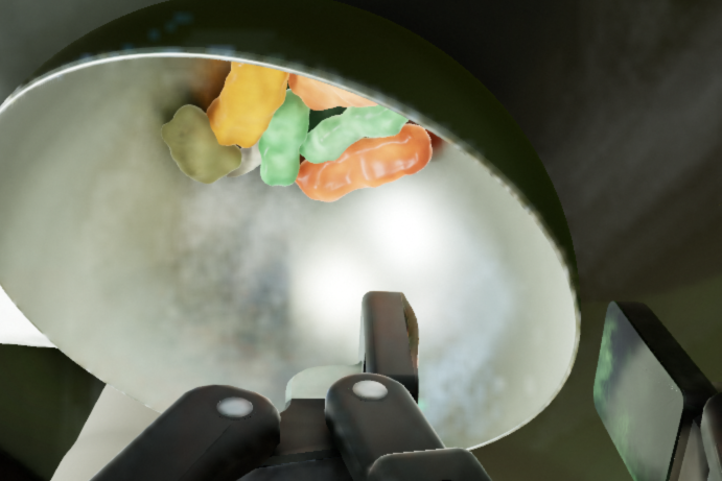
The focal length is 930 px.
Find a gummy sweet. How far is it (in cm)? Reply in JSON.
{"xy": [321, 183], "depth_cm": 22.3}
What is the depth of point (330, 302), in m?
0.240
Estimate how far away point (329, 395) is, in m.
0.127
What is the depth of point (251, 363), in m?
0.239
